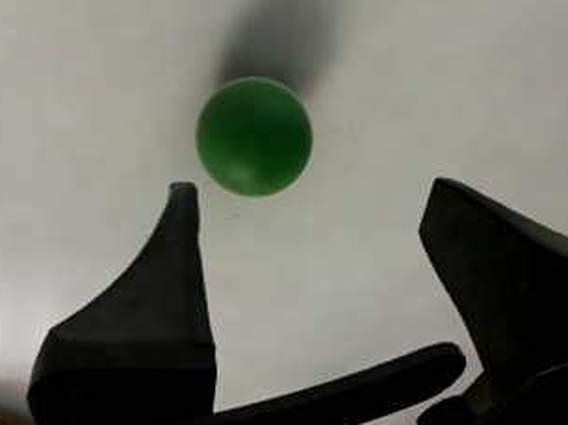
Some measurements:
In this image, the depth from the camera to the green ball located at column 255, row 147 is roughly 147 mm.
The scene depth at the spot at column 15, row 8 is 137 mm.
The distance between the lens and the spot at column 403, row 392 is 51 mm.
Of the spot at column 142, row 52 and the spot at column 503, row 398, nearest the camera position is the spot at column 503, row 398.
